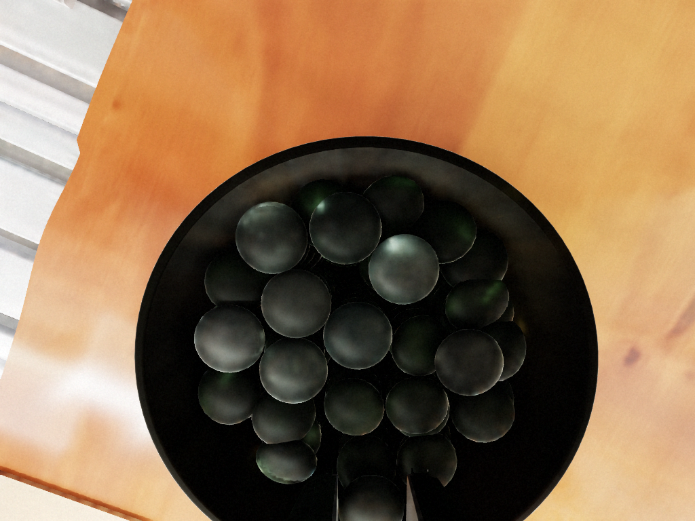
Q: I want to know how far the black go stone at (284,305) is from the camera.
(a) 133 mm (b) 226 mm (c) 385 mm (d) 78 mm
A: d
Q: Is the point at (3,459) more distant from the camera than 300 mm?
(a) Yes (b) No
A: b
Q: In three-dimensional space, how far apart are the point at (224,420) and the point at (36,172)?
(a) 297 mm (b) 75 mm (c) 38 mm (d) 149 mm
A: d
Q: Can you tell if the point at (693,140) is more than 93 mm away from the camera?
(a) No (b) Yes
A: b
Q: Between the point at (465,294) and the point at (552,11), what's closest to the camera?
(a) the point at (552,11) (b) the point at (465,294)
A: b
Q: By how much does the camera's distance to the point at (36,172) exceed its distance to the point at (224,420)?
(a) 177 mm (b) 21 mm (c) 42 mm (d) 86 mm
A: c
